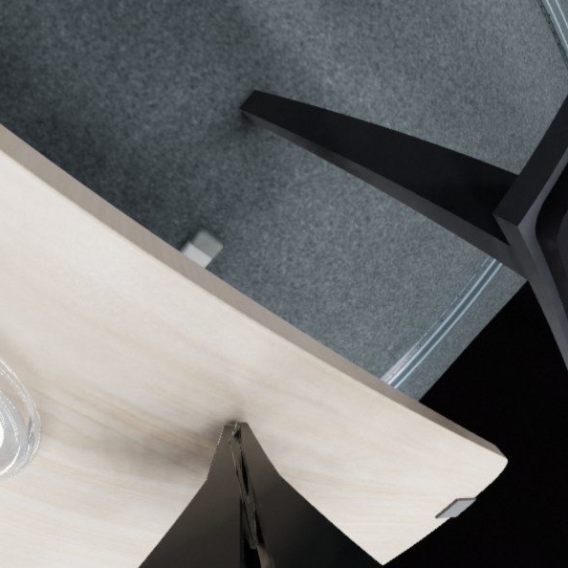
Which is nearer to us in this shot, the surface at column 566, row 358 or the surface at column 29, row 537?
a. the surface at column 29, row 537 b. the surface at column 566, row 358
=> a
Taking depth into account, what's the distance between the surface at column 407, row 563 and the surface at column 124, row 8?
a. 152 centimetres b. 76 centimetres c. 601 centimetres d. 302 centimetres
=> a
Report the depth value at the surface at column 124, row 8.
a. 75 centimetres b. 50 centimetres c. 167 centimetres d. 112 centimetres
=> b
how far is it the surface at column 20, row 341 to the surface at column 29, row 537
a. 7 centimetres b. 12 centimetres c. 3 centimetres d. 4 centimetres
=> b
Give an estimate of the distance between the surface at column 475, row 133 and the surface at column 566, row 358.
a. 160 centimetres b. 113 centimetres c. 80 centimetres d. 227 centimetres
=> c
